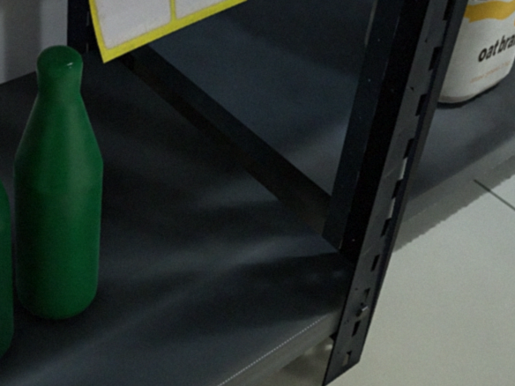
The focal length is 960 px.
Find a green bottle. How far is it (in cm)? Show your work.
Pixel: (56, 161)
Edge pixels: (13, 182), (102, 182)
Apparent size = 102 - 13 = 89 px
Actual size ≈ 5.9 cm
Distance = focal length × actual size / apparent size = 960 × 5.9 / 89 = 63.6 cm
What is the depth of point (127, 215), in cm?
78.9
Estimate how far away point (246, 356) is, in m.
0.69
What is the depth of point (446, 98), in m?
0.94
